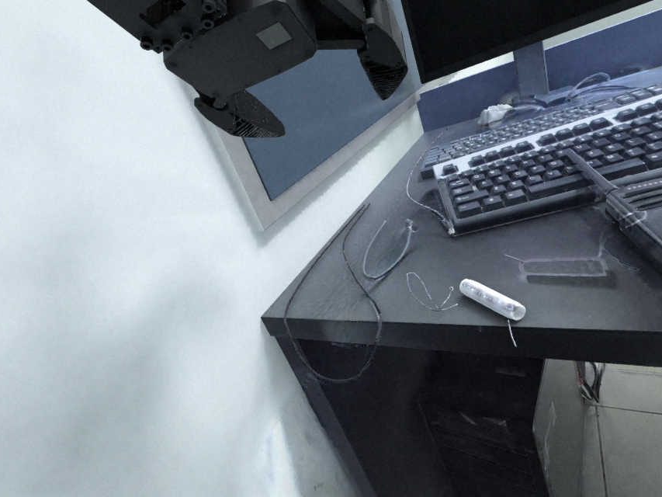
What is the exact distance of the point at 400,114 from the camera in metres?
0.858

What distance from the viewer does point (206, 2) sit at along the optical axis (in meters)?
0.139

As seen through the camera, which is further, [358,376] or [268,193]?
[268,193]

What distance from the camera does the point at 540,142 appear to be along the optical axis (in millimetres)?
500

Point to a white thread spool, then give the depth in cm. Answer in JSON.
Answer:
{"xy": [481, 291], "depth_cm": 31.7}

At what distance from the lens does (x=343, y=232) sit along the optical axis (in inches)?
23.14

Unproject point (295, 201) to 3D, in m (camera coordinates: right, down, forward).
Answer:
(-0.050, -0.065, 0.495)

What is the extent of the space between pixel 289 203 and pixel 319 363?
214 millimetres

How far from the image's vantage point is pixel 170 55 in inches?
7.39

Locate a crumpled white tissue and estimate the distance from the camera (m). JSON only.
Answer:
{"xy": [488, 119], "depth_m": 0.840}

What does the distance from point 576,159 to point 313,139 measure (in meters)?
0.328

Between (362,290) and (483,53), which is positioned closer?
(362,290)

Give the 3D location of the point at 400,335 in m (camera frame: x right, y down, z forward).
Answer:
(0.066, 0.082, 0.348)

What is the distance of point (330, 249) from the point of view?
546 mm

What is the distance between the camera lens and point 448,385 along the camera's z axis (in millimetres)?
685

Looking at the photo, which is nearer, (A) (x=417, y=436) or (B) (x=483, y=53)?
(A) (x=417, y=436)

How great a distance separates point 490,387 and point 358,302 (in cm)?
40.7

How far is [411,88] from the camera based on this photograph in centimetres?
92.8

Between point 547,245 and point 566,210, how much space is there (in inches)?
2.92
